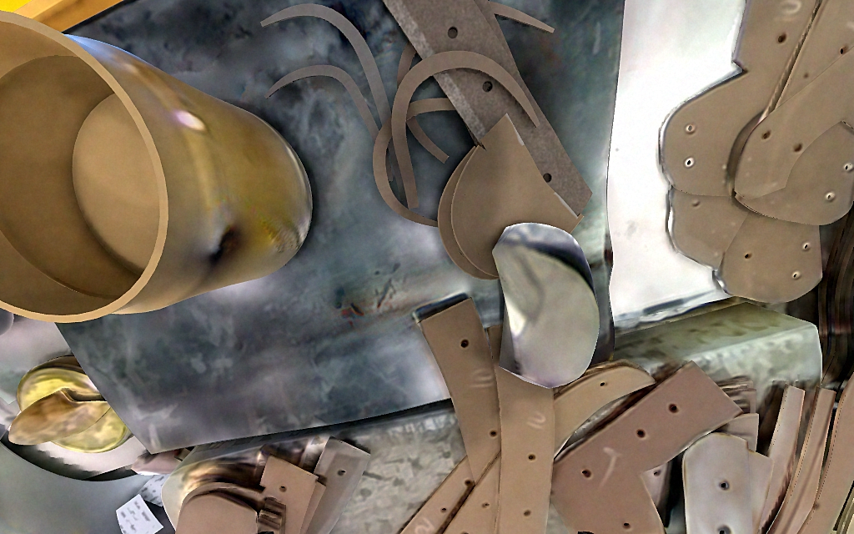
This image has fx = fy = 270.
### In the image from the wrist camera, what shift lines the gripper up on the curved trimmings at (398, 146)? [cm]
1.4 centimetres to the left / 12.5 centimetres up.

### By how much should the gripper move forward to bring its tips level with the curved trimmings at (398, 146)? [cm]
Roughly 6.4 centimetres.

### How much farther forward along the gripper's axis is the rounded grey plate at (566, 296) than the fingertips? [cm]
Roughly 5.0 centimetres.

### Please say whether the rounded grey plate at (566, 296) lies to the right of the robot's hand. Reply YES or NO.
YES.

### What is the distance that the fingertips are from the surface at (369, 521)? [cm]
Roughly 14.9 centimetres.

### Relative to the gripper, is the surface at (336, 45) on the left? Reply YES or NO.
YES.

